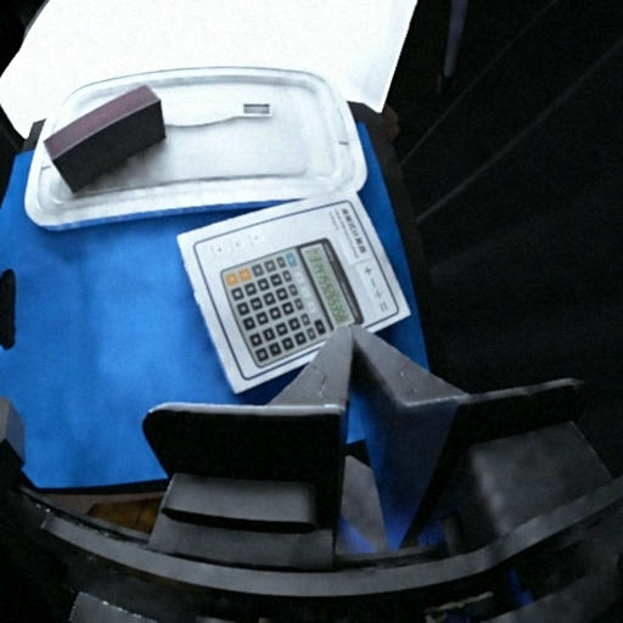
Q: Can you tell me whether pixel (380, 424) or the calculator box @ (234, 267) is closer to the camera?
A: pixel (380, 424)
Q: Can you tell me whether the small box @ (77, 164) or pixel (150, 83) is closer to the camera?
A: small box @ (77, 164)
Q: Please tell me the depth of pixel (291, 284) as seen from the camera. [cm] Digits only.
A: 25.4
